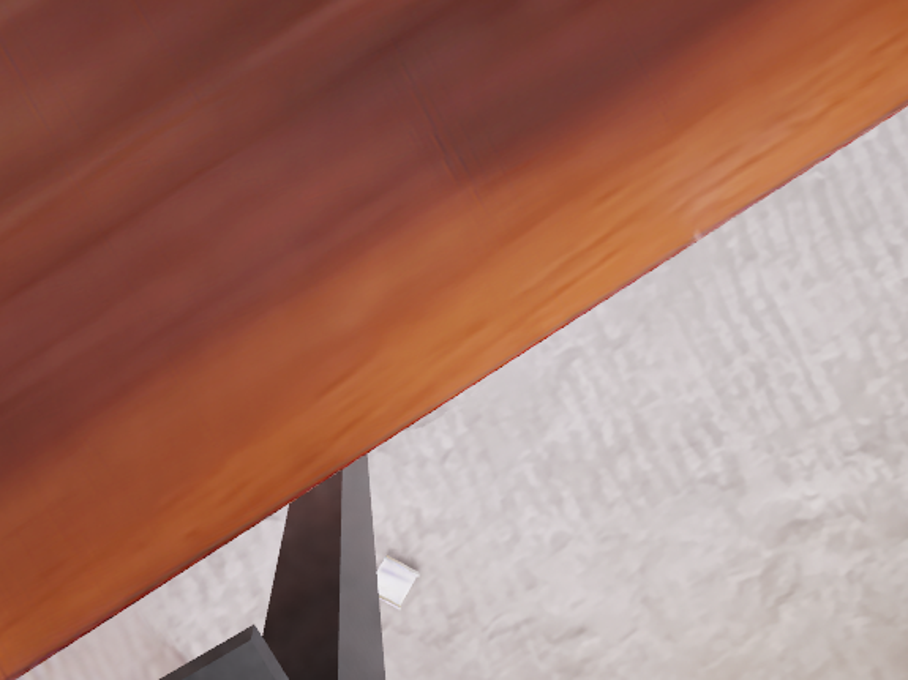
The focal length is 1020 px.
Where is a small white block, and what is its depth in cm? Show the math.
Location: (390, 586)
Edges: (382, 600), (403, 563)
Size in the image = sqrt((403 - 382)^2 + (600 - 563)^2) = 43 px
Actual size ≈ 5.2 cm
Distance from the camera = focal length * actual size / size in the image = 1020 * 5.2 / 43 = 123.3 cm
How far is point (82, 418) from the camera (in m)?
0.290
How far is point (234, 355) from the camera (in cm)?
29.1
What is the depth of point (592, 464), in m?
1.219
